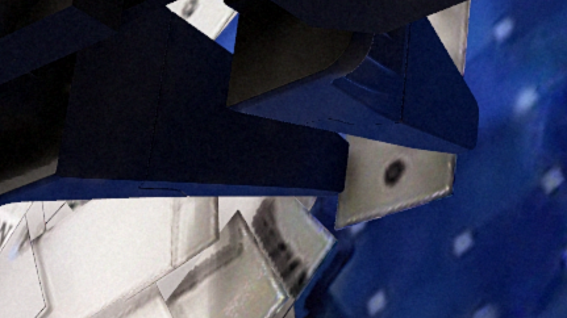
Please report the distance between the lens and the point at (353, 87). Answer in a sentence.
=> The point at (353, 87) sits about 36.3cm away.
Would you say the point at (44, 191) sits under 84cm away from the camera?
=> Yep.
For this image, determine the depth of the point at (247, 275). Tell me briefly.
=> Around 46.7cm.
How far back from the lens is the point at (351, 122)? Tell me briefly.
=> About 38.0cm from the camera.
